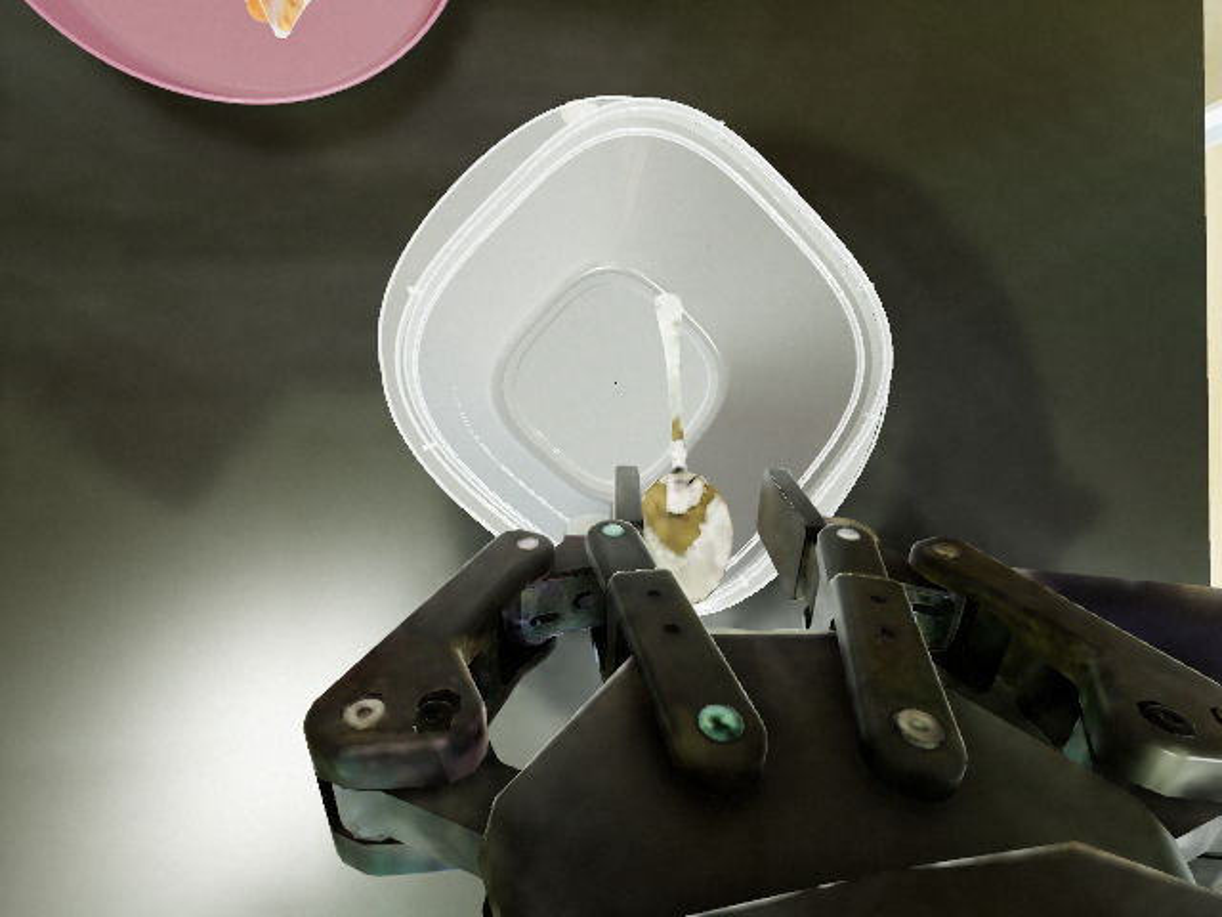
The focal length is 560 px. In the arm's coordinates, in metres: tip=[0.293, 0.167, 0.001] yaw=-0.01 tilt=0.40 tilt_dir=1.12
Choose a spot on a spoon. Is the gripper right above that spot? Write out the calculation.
Spoon: at (680, 528)
Spot straight below the gripper: (654, 482)
Gap right in the image ≈ 0.009 m
Gap up in the image ≈ -0.017 m
Image right, in the arm's axes = (cos(yaw), sin(yaw)) = (cos(-0.01), sin(-0.01)) = (1.000, -0.010)
Image up, in the arm's axes = (-sin(yaw), cos(yaw)) = (0.010, 1.000)
Move = gap right × image right + gap up × image up = 0.009 × (1.000, -0.010) + (-0.017) × (0.010, 1.000) = (0.009, -0.017) m
Goal = tip + move = (0.293, 0.167) + (0.009, -0.017) = (0.302, 0.150) m
Length of the move = √(0.009² + (-0.017)²) = 0.019 m
Lined up (within 0.02 m)? 0.019 < 0.02, so yes
